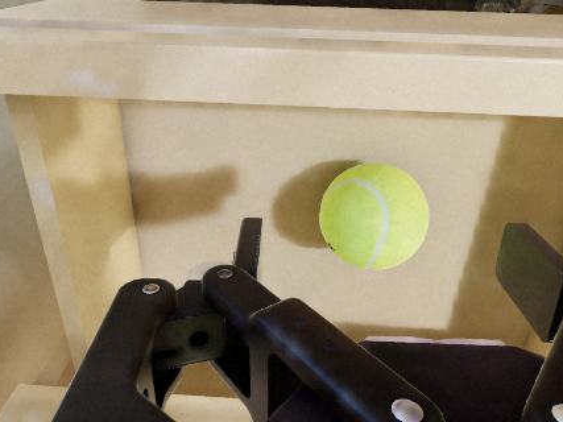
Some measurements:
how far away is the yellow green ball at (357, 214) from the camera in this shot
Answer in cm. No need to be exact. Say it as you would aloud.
twenty-six centimetres

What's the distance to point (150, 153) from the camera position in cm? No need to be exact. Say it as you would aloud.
thirty-one centimetres

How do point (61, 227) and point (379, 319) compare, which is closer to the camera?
point (61, 227)

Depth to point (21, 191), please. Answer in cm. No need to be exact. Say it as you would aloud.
forty-one centimetres

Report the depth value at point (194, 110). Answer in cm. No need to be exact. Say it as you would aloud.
thirty centimetres

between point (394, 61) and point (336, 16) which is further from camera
point (336, 16)

